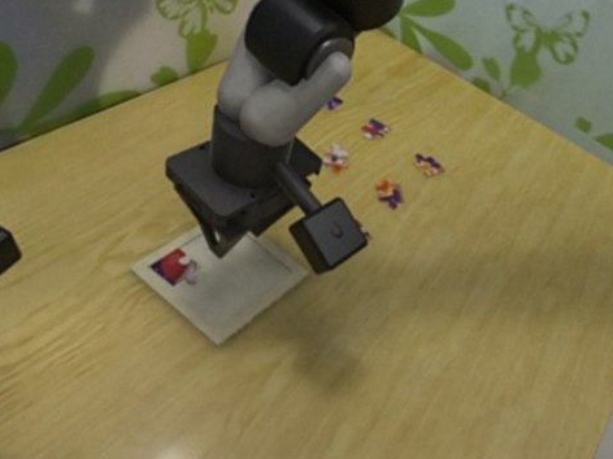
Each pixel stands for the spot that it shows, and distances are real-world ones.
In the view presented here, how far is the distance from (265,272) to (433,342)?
0.168 metres

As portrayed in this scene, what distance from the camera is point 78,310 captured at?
494 millimetres

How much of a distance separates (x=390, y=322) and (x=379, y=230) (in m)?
0.116

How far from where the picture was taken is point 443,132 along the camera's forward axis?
0.738 meters

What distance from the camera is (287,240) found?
1.881ft

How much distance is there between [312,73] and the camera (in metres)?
0.363

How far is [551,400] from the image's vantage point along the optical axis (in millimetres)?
486

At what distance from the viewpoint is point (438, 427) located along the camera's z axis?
45.8 centimetres

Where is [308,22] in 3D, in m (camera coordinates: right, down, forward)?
(0.003, -0.127, 0.352)

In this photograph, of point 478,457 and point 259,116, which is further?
point 478,457

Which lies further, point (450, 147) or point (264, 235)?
point (450, 147)

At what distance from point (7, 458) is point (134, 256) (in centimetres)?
18.2

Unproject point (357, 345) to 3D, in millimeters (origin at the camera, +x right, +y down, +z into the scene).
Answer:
(48, 102, 501)

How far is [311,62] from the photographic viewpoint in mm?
357

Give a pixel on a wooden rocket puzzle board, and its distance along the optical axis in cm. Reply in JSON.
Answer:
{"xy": [225, 313], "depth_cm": 50.5}

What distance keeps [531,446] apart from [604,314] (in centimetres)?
19.1

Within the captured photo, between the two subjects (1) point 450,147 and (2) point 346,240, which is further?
(1) point 450,147

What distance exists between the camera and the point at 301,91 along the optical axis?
36.8 centimetres
